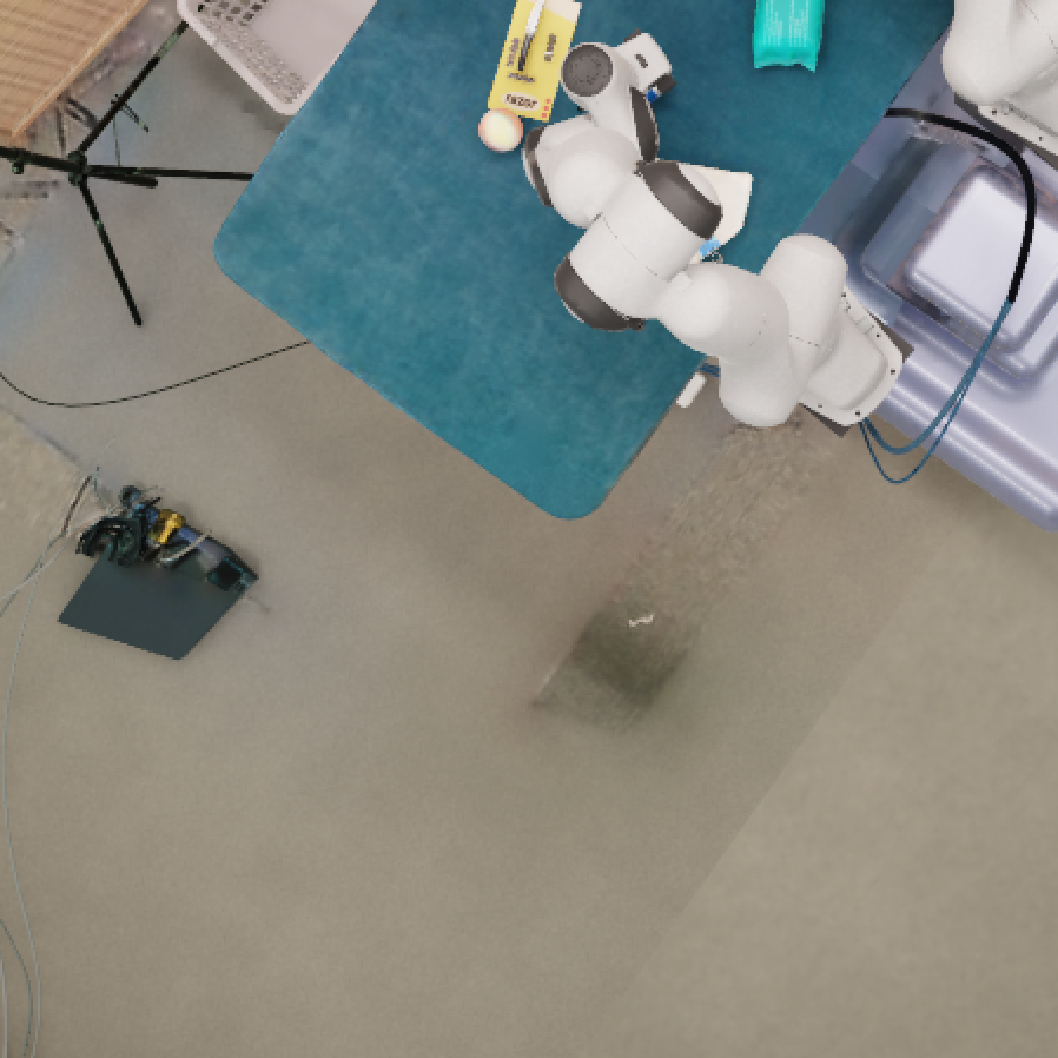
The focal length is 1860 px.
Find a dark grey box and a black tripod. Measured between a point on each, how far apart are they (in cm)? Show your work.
Dark grey box: at (180, 606), depth ≈ 358.9 cm
Black tripod: at (78, 177), depth ≈ 319.7 cm
Difference across the image ≈ 77.0 cm
Depth difference = 358.9 − 319.7 = 39.2 cm
Distance = √(difference across the image² + depth difference²) = √(77.0² + 39.2²) = 86.4 cm
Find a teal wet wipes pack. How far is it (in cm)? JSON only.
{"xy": [795, 8], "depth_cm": 268.9}
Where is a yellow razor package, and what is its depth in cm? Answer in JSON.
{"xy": [529, 81], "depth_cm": 275.5}
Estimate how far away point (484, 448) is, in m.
2.808
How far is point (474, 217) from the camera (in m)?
2.788
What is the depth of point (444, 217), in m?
2.792
